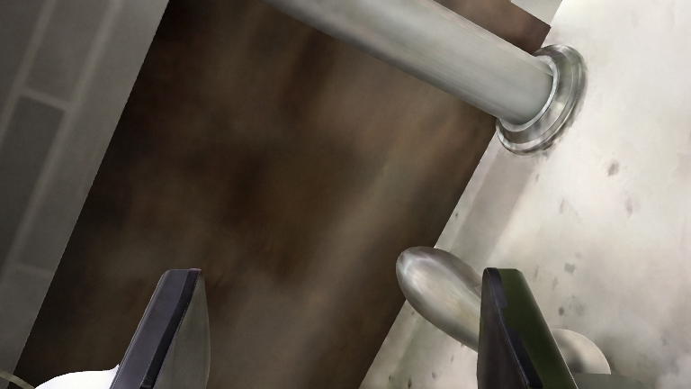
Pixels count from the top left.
Operator: How far into the scene is the tap lever @ (456, 290), counting from the camera?
Robot: 20.6 centimetres
Operator: Find the distance between pixel (219, 41) and the camera.
Robot: 25.7 centimetres
Operator: How far is pixel (595, 217) from where the picture was taken?
Robot: 24.7 centimetres
Operator: What's the distance between pixel (219, 41) and the tap lever @ (456, 290)?
Robot: 12.2 centimetres
